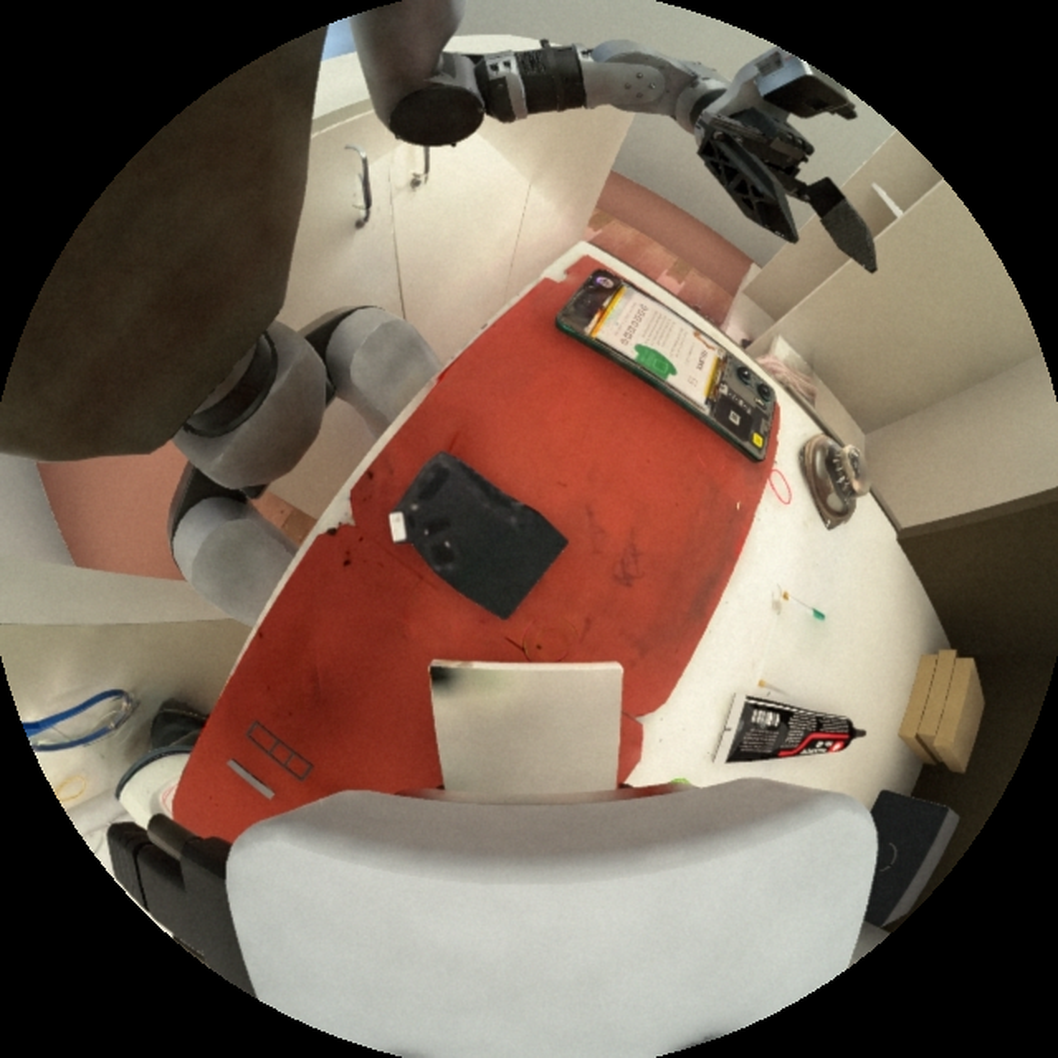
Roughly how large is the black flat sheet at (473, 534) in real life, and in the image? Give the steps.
Actual size: about 7.5 cm
Edge pixels: (408, 489), (539, 580)
Size in the image = sqrt((539 - 408)^2 + (580 - 489)^2) = 160 px
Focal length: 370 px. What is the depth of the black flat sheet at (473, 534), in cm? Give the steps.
Distance = focal length * actual size / size in the image = 370 * 7.5 / 160 = 17.3 cm
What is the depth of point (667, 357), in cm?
21.0
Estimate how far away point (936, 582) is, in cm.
24.0
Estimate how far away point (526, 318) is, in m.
0.204
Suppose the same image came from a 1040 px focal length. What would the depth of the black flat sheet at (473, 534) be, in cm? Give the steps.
Distance = focal length * actual size / size in the image = 1040 * 7.5 / 160 = 48.8 cm
